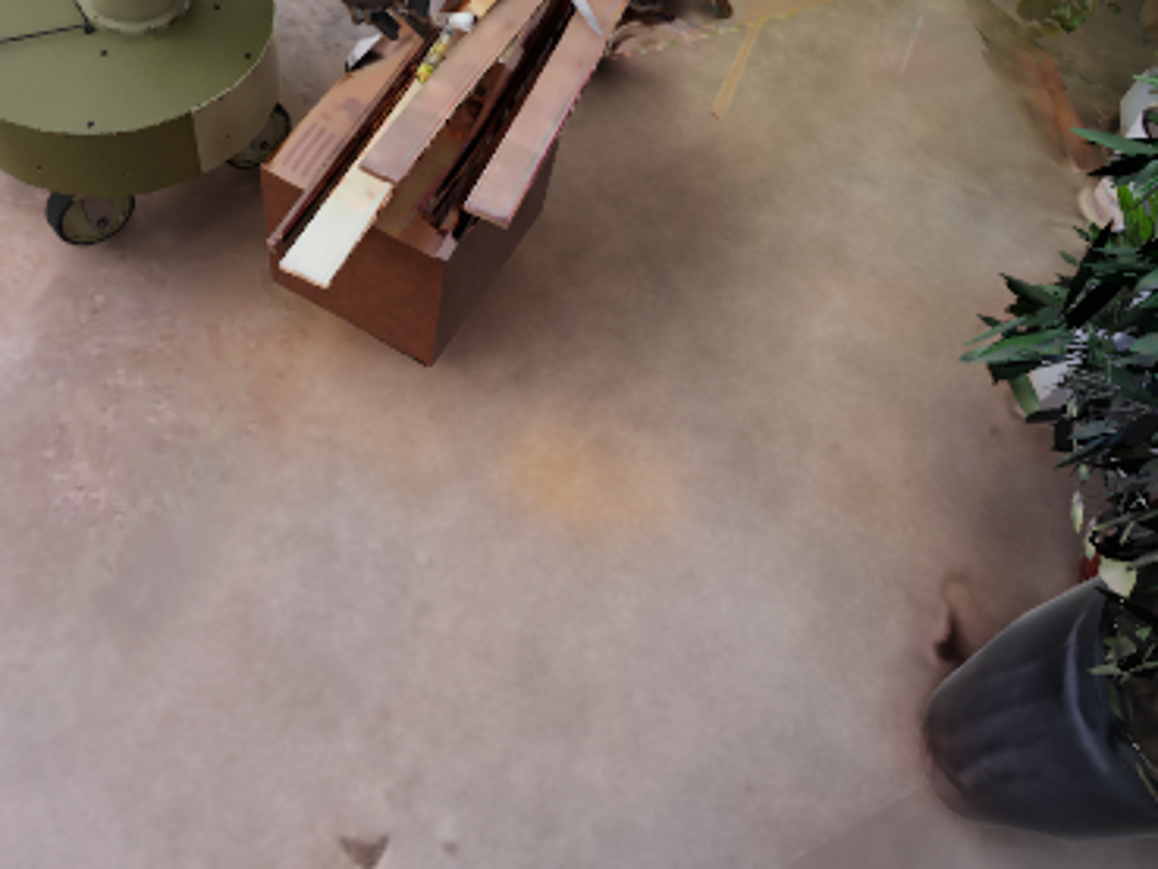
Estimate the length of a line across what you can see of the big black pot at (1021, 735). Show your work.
Physical size ≈ 92.0 cm
Edges: (1129, 138), (1129, 839)
Apparent size = 839 - 138 = 701 px
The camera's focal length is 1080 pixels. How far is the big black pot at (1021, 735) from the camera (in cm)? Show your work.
Depth = focal length · physical size / apparent size = 1080 · 92.0 / 701 = 141.7 cm
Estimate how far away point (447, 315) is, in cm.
173.1
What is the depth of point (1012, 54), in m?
2.527
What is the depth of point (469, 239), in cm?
162.1
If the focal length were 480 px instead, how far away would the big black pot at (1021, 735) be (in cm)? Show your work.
Depth = focal length · physical size / apparent size = 480 · 92.0 / 701 = 63.0 cm
